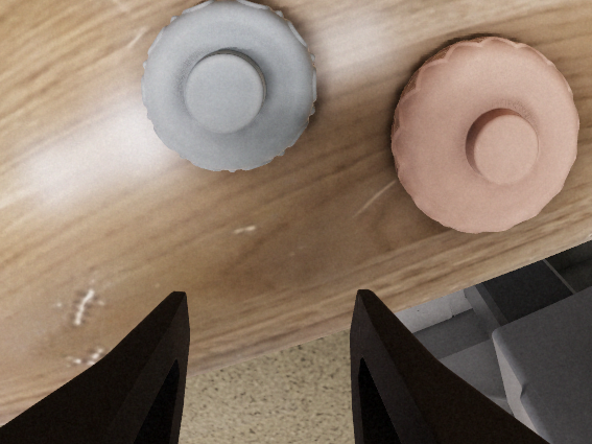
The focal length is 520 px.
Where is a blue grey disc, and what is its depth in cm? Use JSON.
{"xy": [215, 113], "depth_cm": 16.2}
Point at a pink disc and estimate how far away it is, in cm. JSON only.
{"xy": [473, 101], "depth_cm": 17.4}
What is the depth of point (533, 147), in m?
0.17
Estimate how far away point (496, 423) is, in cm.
6.1
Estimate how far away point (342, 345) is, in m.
1.29
